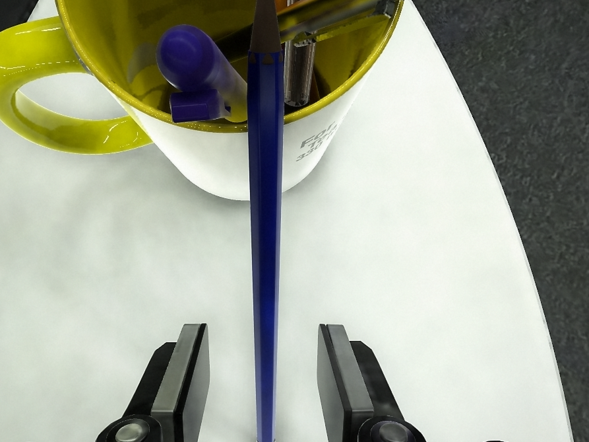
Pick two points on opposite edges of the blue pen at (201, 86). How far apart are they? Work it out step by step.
Actual size ≈ 1.1 cm
Edges: (201, 30), (201, 120)
Apparent size = 120 − 30 = 90 px
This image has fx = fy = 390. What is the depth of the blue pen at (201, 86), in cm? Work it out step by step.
Distance = focal length × actual size ÷ apparent size = 390 × 1.1 ÷ 90 = 4.8 cm
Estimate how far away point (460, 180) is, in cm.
18.1
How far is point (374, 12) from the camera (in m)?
0.083
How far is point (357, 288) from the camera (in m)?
0.176
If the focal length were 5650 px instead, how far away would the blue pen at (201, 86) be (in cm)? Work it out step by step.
Distance = focal length × actual size ÷ apparent size = 5650 × 1.1 ÷ 90 = 69.1 cm
